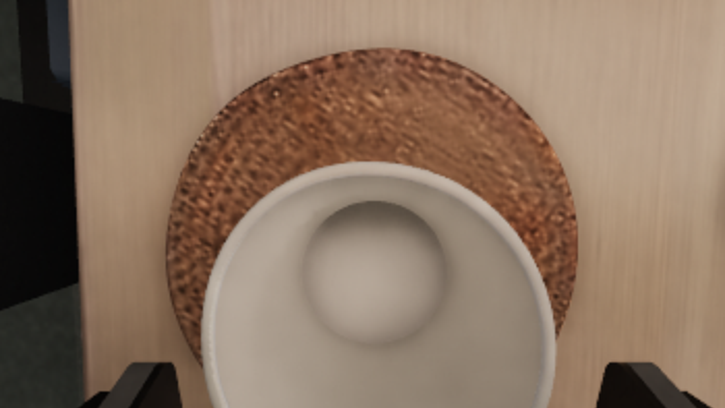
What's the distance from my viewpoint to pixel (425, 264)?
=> The picture puts pixel (425, 264) at a depth of 16.4 centimetres.
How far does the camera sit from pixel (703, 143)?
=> From where the picture was taken, pixel (703, 143) is about 17.3 centimetres away.
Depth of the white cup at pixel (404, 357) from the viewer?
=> In this image, the depth of the white cup at pixel (404, 357) is roughly 15.1 centimetres.
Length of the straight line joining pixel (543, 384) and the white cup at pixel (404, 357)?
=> The distance separating pixel (543, 384) and the white cup at pixel (404, 357) is roughly 6.7 centimetres.
